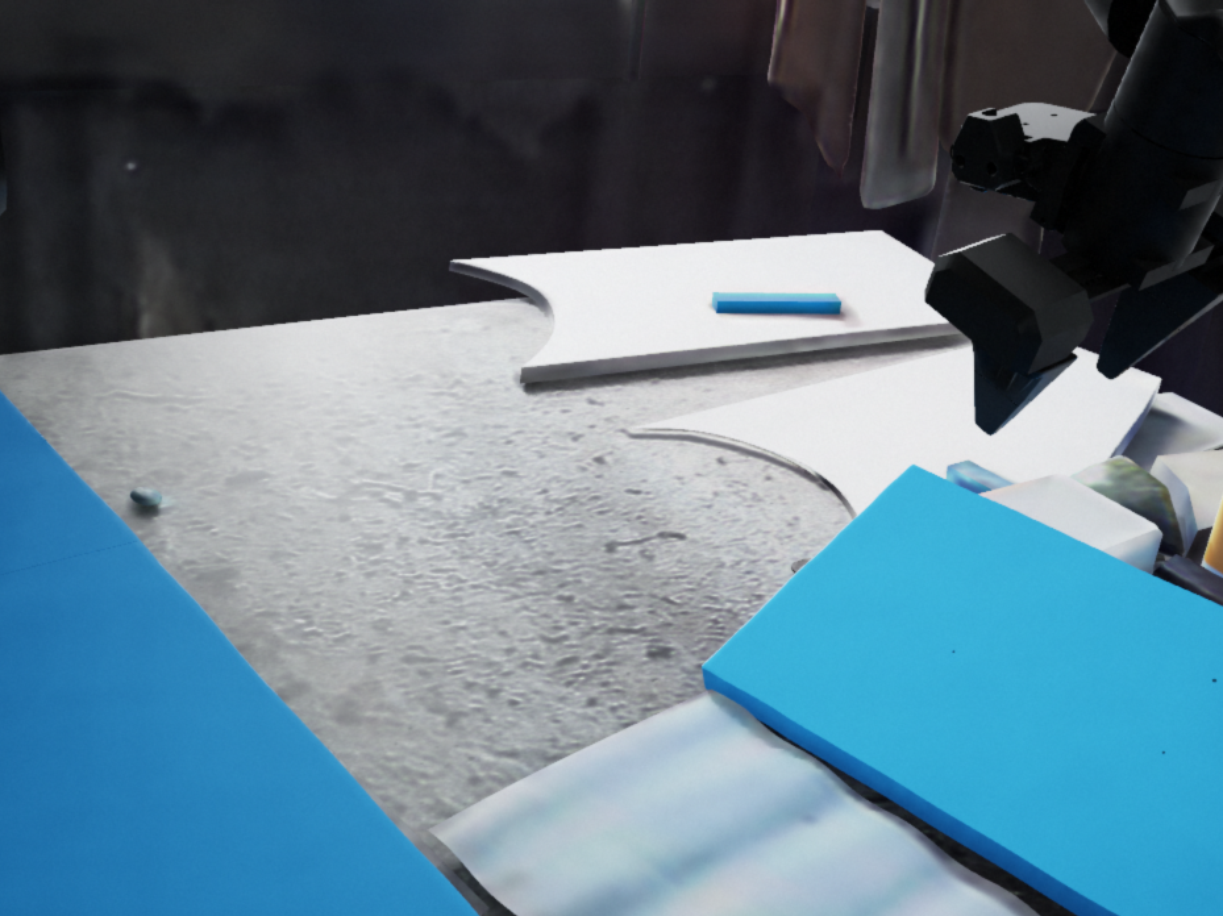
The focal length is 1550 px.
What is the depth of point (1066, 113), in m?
0.71
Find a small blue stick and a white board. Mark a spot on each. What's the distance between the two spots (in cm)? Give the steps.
Small blue stick: at (724, 303), depth ≈ 122.7 cm
White board: at (606, 287), depth ≈ 126.2 cm
Gap in the image plane ≈ 9.6 cm
Depth gap = 126.2 − 122.7 = 3.5 cm
Straight-line distance = √(gap in the image plane² + depth gap²) = √(9.6² + 3.5²) = 10.2 cm
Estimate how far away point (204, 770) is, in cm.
68.2
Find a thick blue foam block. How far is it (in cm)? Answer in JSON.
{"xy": [1056, 746], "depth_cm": 72.0}
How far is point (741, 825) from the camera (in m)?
0.70
